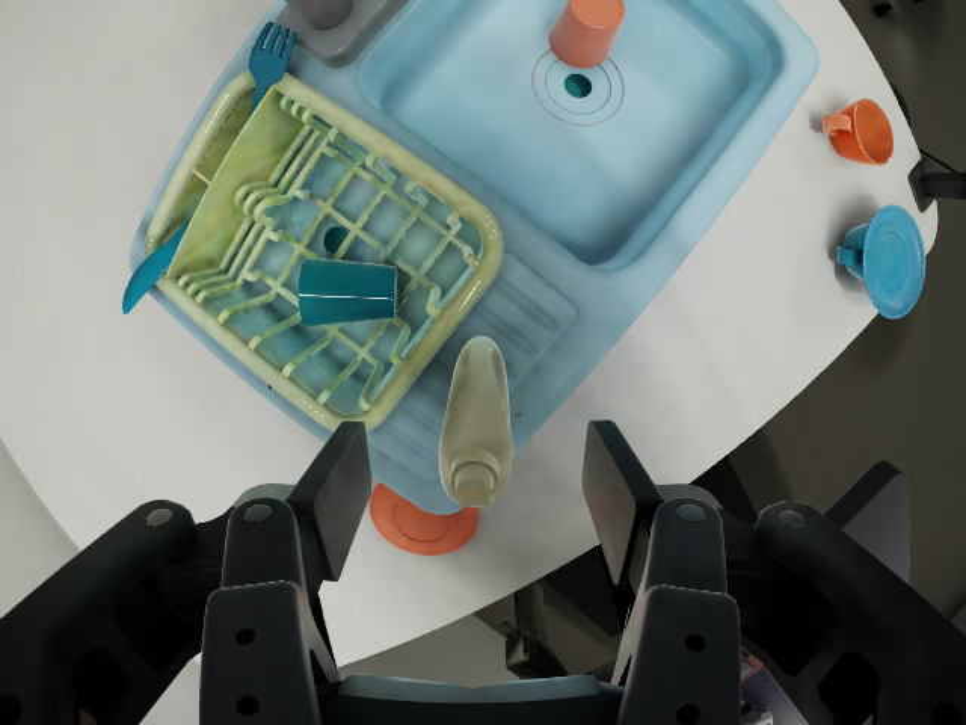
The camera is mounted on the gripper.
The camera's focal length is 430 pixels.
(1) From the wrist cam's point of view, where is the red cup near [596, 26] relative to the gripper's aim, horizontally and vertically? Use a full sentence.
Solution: Before approaching the red cup near [596, 26], the arm must first move 61mm to the right and 172mm up.
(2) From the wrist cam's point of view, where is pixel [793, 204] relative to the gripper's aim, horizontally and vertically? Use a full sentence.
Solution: Before approaching pixel [793, 204], the arm must first move 260mm to the right and 100mm up.
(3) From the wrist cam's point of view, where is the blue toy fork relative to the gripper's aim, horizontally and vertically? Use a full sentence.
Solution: Before approaching the blue toy fork, the arm must first move 106mm to the left and 145mm up.
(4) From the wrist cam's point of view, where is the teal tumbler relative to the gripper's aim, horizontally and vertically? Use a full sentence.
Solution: Before approaching the teal tumbler, the arm must first move 61mm to the left and 26mm up.
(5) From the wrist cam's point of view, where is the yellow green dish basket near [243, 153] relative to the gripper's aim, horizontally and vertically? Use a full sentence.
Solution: Before approaching the yellow green dish basket near [243, 153], the arm must first move 128mm to the left and 108mm up.
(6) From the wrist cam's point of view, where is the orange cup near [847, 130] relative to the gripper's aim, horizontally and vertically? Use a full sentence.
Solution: Before approaching the orange cup near [847, 130], the arm must first move 299mm to the right and 170mm up.
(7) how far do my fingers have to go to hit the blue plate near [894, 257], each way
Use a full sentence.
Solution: The arm brings its fingertips to the blue plate near [894, 257] by translating the gripper 356mm to the right, 71mm up and 156mm forward.
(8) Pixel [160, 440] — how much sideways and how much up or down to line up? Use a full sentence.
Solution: To center pixel [160, 440] on the tool axis, the gripper moves 328mm to the left and 123mm down.
